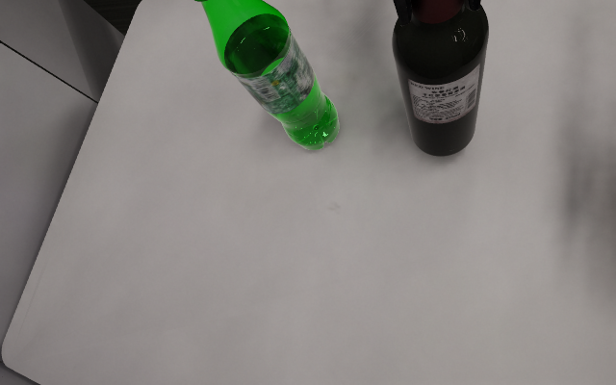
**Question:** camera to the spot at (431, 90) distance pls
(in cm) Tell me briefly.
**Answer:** The depth is 26.2 cm.

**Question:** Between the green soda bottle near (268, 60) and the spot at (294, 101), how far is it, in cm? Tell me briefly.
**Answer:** Around 6.2 cm.

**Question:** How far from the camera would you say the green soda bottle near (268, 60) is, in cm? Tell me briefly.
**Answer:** I'd say 29.8 cm.

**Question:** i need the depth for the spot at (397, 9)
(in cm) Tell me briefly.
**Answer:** 20.7 cm or so.

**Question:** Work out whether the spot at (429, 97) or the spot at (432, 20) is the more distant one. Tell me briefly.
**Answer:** The spot at (429, 97).

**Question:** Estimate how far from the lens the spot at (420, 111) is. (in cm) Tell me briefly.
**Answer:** Estimated at 29.7 cm.

